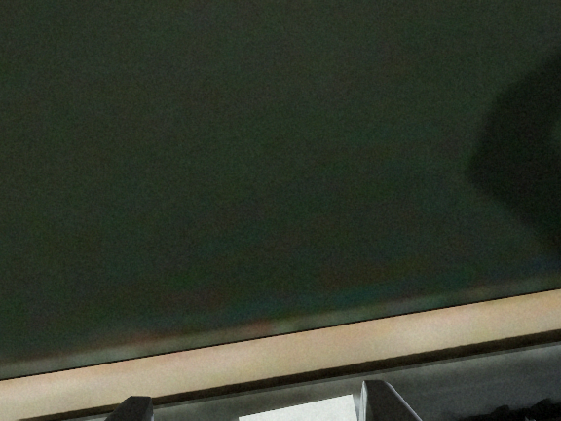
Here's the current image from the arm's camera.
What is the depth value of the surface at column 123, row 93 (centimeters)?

17.7 centimeters.

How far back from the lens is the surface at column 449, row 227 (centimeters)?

17.9 centimeters.

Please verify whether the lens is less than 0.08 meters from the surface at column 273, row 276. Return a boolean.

False

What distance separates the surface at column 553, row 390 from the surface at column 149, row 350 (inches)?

3.2 inches.

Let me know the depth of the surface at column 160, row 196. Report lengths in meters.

0.177 meters.

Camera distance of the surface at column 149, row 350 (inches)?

7.0 inches.

